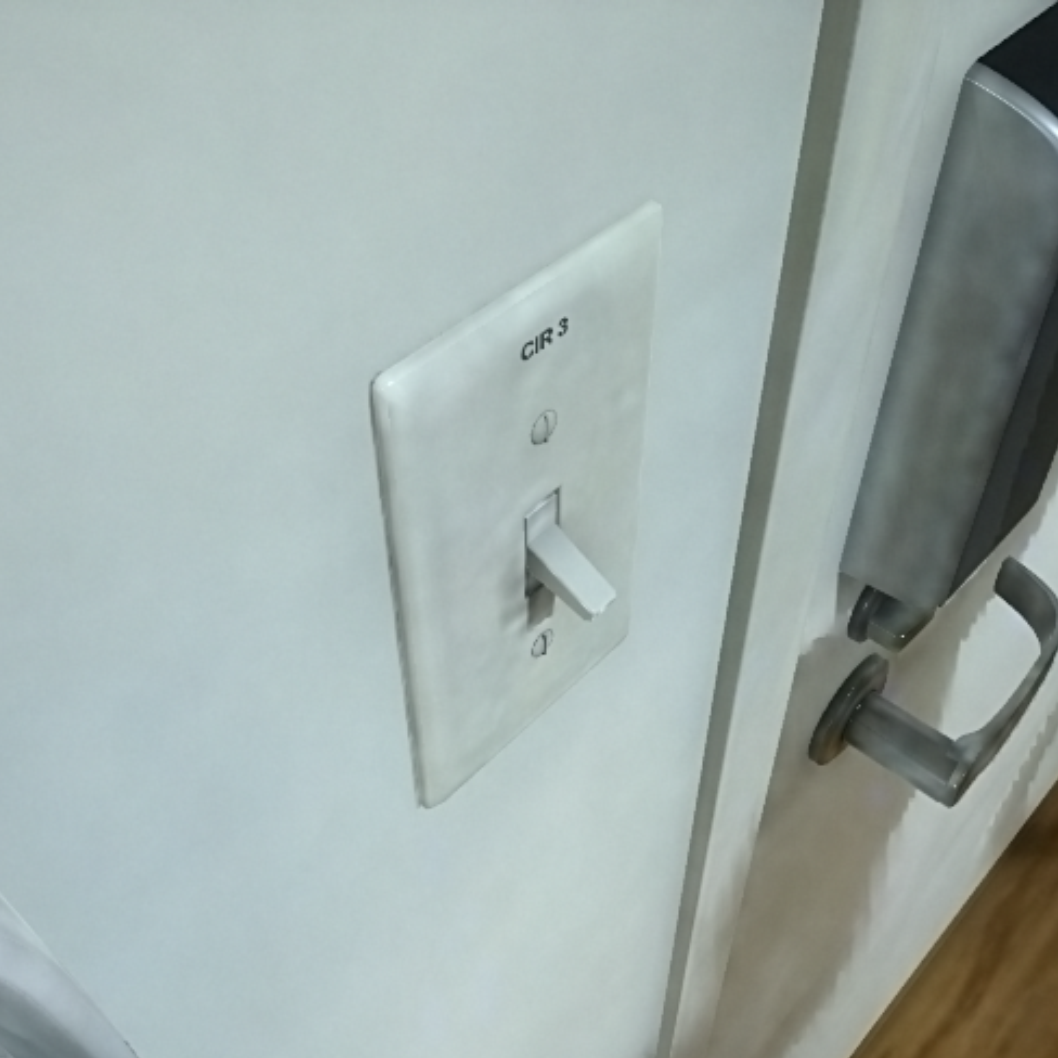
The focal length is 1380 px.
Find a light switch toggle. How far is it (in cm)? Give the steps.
Pixel: (562, 577)
Edges: (533, 538), (604, 610)
Apparent size = sqrt((604 - 533)^2 + (610 - 538)^2) = 101 px
Physical size ≈ 1.9 cm
Depth = focal length * physical size / apparent size = 1380 * 1.9 / 101 = 26.0 cm
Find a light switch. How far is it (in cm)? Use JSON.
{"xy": [553, 393], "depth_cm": 24.0}
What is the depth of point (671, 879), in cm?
48.9
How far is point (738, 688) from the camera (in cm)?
40.6
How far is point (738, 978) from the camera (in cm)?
70.7
